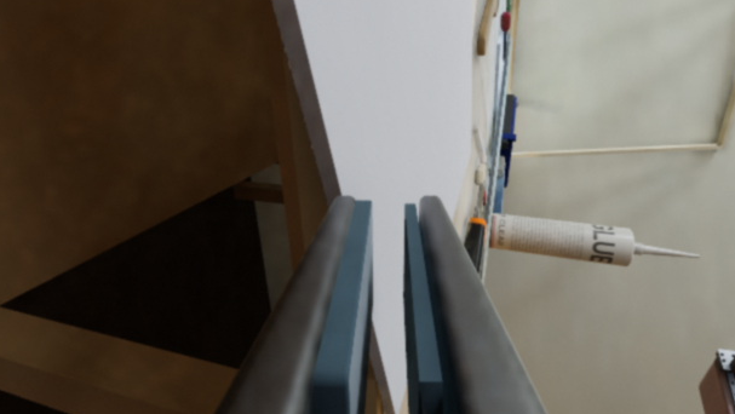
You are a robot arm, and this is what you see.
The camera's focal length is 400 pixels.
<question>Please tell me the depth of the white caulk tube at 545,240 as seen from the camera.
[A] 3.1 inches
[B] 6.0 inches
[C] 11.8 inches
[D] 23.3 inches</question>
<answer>[D] 23.3 inches</answer>
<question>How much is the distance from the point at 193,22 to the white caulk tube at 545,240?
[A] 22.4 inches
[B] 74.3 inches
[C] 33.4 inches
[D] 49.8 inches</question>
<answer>[C] 33.4 inches</answer>
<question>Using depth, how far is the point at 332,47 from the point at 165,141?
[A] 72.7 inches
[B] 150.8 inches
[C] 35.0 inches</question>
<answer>[C] 35.0 inches</answer>
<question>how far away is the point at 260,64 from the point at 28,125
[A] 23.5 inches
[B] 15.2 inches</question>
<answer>[A] 23.5 inches</answer>
